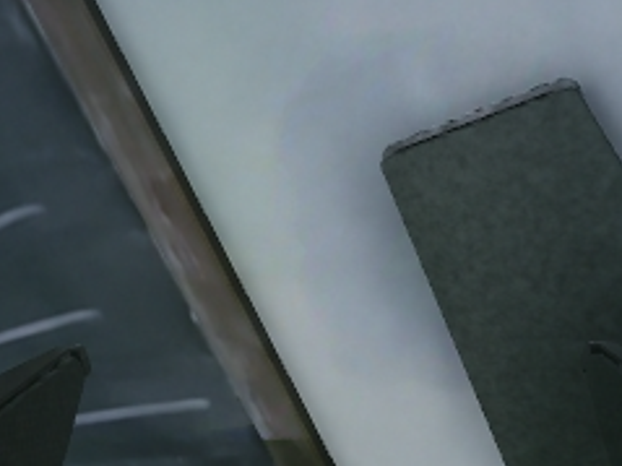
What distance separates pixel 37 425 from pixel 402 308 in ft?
0.436

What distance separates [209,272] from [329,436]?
8.2 centimetres

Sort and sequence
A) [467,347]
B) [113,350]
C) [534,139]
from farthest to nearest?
[113,350], [467,347], [534,139]

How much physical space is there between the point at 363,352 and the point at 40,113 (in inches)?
6.26

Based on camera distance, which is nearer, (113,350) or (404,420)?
(404,420)

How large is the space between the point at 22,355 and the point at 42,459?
0.235 metres

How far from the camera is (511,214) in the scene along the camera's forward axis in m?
0.138

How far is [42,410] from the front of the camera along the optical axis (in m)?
0.082

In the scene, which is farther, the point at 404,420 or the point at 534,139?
the point at 404,420

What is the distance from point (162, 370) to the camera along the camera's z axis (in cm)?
25.0

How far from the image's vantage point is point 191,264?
0.218 metres

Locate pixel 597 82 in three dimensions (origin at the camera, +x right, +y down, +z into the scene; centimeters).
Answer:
(7.7, -4.0, 14.6)

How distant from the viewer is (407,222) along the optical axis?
0.151 m

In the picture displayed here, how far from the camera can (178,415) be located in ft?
0.838

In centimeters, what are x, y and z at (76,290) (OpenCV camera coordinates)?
(-10.4, 2.6, 25.5)

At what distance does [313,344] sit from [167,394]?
0.266 ft

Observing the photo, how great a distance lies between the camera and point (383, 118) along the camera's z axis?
0.570 feet

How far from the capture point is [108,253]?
23.9 centimetres

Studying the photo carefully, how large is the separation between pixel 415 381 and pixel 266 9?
0.449 feet

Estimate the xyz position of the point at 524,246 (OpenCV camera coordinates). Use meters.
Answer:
(0.054, 0.003, 0.140)

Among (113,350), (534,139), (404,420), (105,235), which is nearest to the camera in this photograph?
(534,139)

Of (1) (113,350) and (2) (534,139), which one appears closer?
(2) (534,139)

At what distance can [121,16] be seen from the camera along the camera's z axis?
202mm
